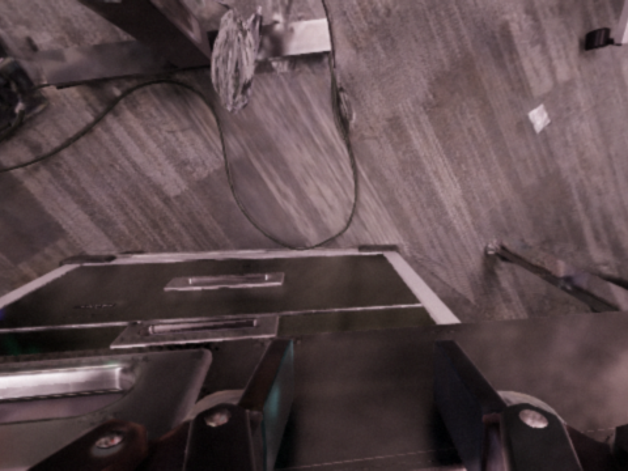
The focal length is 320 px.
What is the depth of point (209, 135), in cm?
80.6
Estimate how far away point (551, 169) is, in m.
0.943
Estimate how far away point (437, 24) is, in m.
0.801
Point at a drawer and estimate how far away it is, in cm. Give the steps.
Location: (300, 283)
Opposite edges: (14, 301), (401, 277)
Apparent size = √((401 − 14)² + (301 − 277)²) = 388 px
Real size ≈ 64.4 cm
Depth = focal length × real size ÷ apparent size = 320 × 64.4 ÷ 388 = 53.1 cm
